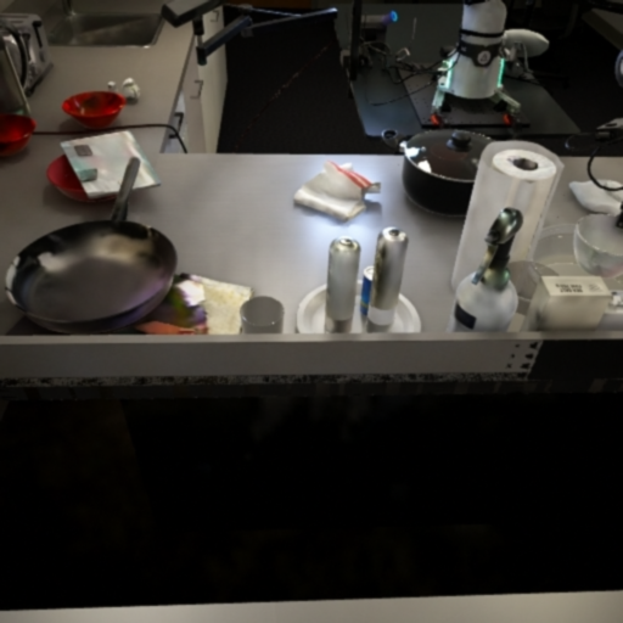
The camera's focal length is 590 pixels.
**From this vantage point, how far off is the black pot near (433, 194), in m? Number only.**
1.34

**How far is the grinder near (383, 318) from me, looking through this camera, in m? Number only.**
1.04

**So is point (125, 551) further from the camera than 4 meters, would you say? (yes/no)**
no

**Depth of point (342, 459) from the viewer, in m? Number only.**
1.42

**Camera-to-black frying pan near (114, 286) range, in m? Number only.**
1.15

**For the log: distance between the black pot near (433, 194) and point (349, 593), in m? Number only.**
1.10

